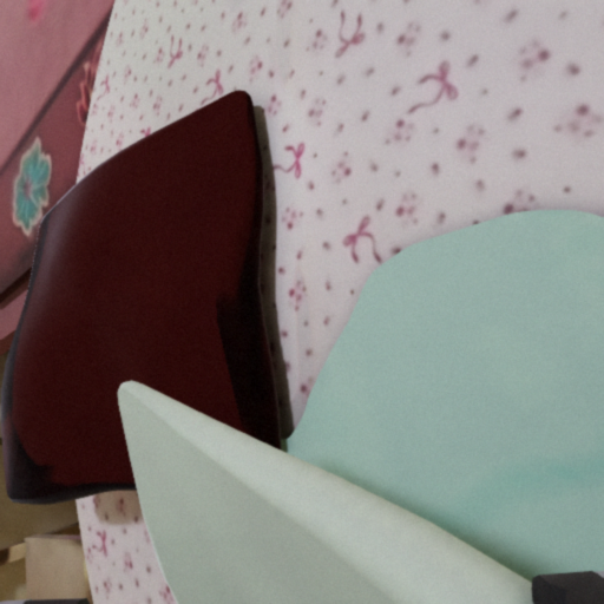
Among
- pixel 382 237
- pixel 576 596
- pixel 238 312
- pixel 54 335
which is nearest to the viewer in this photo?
pixel 576 596

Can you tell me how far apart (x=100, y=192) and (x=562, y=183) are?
12.29 inches

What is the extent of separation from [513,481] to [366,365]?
0.09 meters

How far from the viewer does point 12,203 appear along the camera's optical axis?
84.2 centimetres

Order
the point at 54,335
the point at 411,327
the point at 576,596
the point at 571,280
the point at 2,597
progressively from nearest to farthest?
1. the point at 576,596
2. the point at 571,280
3. the point at 411,327
4. the point at 54,335
5. the point at 2,597

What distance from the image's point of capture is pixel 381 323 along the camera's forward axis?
0.785 feet

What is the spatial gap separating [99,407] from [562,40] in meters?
0.35

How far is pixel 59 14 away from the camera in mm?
757

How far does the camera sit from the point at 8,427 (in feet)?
1.16

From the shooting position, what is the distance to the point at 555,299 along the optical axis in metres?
0.19

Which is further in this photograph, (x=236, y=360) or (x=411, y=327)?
(x=236, y=360)

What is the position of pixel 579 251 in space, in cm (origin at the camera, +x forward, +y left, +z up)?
(18.3, -11.5, 2.1)

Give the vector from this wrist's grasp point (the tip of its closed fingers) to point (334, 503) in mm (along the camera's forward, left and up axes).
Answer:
(29, -6, 9)

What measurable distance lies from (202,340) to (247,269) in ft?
0.17

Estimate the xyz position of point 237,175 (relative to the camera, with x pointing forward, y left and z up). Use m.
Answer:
(0.297, 0.043, 0.086)

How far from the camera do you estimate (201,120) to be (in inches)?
12.64

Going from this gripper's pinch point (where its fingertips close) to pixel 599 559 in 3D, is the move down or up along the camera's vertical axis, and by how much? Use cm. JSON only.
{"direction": "down", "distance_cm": 4.2}

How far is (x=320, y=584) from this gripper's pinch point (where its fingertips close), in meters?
0.04

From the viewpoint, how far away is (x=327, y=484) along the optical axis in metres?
0.11

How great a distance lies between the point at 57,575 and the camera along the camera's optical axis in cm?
113.7

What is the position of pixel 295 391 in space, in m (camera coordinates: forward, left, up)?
(0.282, 0.004, -0.057)

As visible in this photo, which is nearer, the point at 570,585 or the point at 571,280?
the point at 570,585

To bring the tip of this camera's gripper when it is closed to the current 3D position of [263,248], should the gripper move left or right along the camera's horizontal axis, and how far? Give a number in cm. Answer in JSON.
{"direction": "left", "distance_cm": 2.9}

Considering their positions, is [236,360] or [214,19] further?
[214,19]

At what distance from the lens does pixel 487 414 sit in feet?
0.66

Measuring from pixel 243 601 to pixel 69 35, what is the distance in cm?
86.3

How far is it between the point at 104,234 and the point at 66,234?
0.05 m
